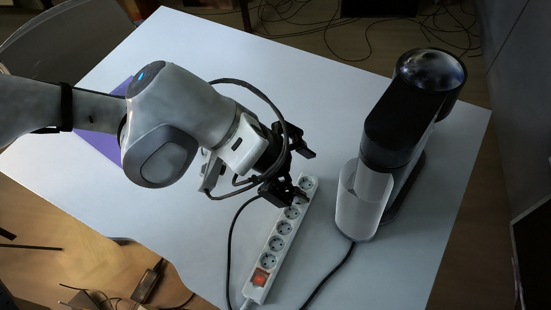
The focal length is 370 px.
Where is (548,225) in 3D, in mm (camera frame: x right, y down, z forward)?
(930, 240, 1259)

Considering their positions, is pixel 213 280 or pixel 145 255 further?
pixel 145 255

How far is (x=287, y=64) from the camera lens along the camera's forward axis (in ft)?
3.92

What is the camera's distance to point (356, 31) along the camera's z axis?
2.35 m

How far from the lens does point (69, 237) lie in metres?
1.75

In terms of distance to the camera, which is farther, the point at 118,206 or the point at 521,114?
the point at 521,114

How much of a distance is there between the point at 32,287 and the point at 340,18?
2254 mm

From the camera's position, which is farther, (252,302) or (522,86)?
(522,86)

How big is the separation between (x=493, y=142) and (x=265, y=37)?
1.45 metres

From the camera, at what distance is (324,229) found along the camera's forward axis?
34.82 inches

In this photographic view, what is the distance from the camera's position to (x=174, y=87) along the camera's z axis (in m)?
0.48

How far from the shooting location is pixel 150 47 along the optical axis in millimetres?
1296

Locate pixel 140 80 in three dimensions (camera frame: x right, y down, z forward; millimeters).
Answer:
(-175, -97, 479)

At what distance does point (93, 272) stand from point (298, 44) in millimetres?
1691

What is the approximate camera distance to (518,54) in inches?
66.88

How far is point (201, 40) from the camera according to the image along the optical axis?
4.243 feet

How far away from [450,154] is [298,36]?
1626 mm
